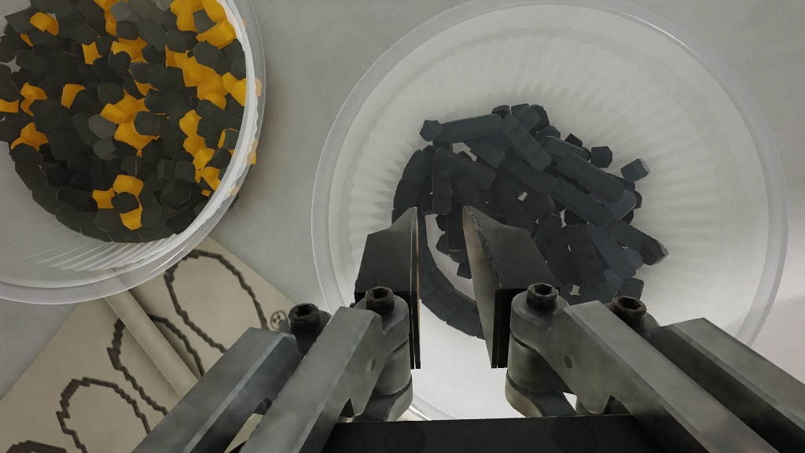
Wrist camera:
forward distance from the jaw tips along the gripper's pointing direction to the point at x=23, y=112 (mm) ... 49
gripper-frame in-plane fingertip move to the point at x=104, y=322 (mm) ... left 154, down 67
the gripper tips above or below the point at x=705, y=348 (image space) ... above
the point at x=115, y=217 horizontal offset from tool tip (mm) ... left 131
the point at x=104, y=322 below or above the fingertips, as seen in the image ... below
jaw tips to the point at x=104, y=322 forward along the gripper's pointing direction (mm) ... 23
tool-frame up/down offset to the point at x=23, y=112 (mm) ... up 24
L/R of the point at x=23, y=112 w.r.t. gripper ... left
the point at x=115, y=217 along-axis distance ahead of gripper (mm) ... 22
